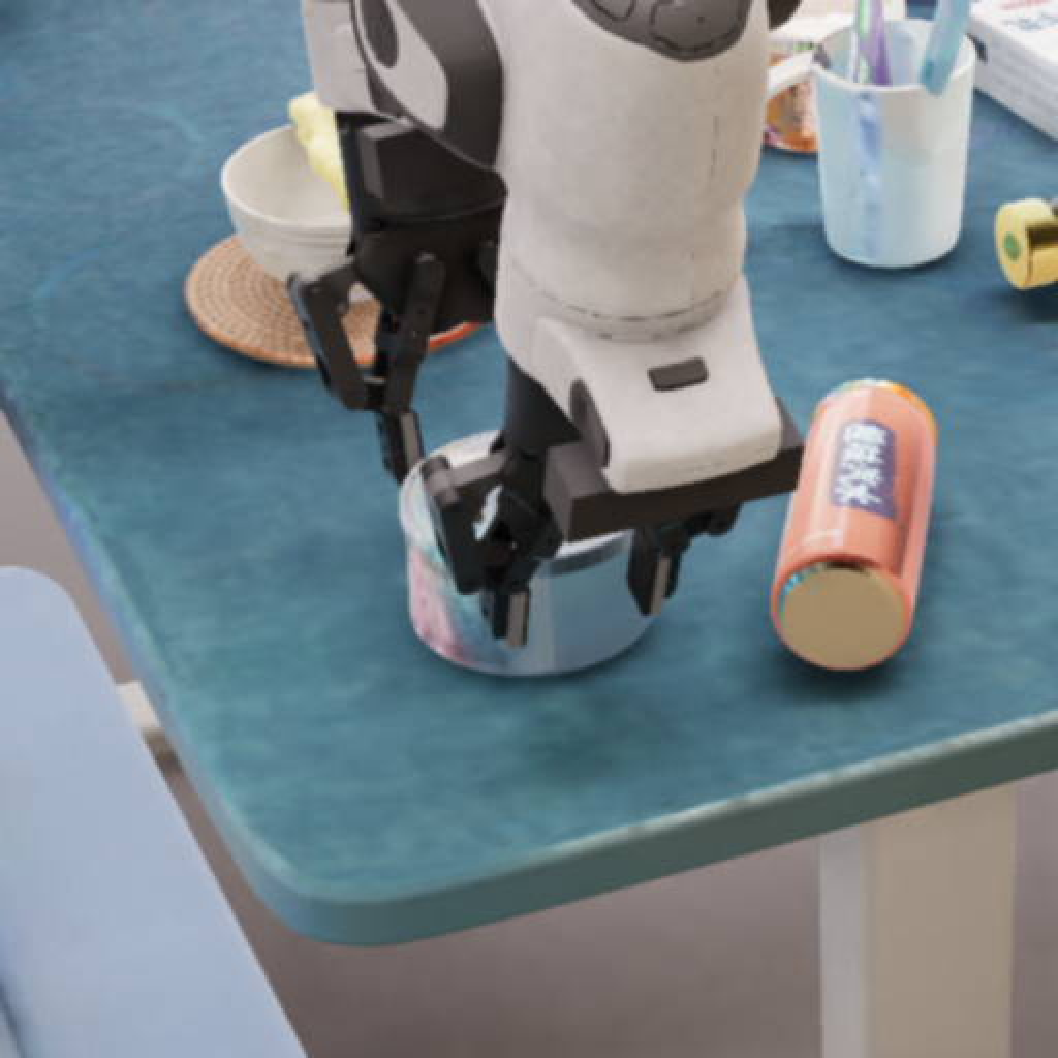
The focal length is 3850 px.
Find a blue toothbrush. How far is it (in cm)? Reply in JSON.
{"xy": [932, 77], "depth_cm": 178.6}
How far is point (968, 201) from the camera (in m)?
1.91
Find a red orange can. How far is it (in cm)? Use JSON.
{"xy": [856, 472], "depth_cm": 159.1}
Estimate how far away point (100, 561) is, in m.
1.67
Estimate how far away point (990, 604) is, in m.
1.61
